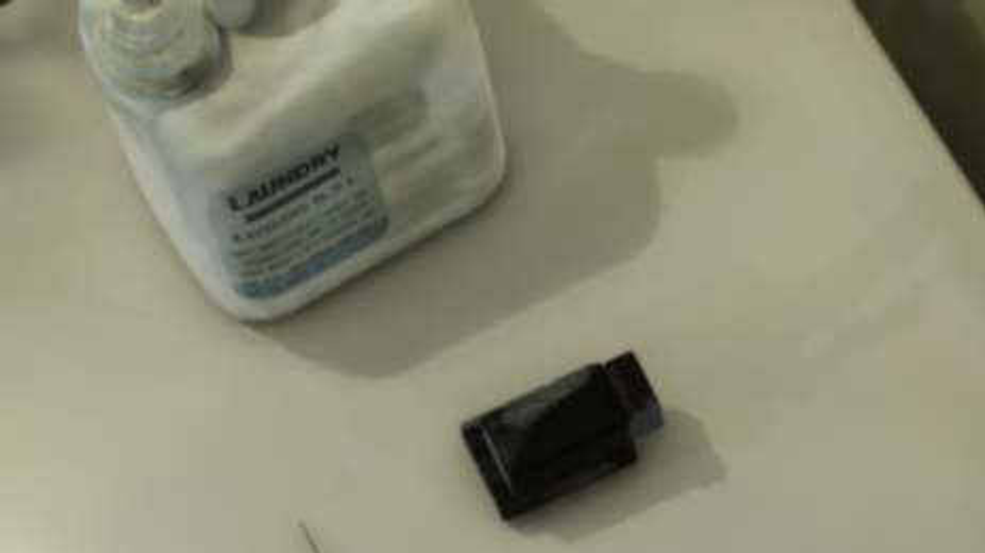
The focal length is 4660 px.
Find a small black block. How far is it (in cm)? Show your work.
Location: (588, 420)
Edges: (478, 475), (655, 393)
Size in the image = √((655 − 478)² + (475 − 393)²) = 195 px
Actual size ≈ 10.9 cm
Distance = focal length × actual size ÷ size in the image = 4660 × 10.9 ÷ 195 = 260.5 cm
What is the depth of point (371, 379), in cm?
260.3
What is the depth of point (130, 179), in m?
2.66
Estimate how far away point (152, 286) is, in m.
2.64
